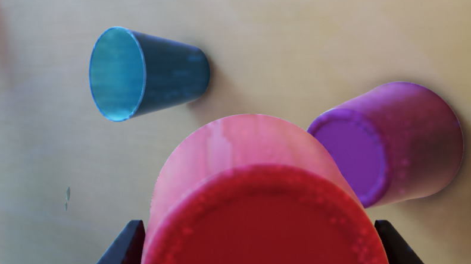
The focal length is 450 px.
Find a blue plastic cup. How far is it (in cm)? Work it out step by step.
Pixel: (174, 79)
Edges: (89, 67), (201, 95)
Span in pixels = sqrt((201 - 89)^2 + (95 - 67)^2) = 115 px
True span: about 9.9 cm
Distance = focal length * true span / span in pixels = 450 * 9.9 / 115 = 38.7 cm
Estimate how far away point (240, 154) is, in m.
0.105
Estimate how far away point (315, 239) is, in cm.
9.3
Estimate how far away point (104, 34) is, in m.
0.369
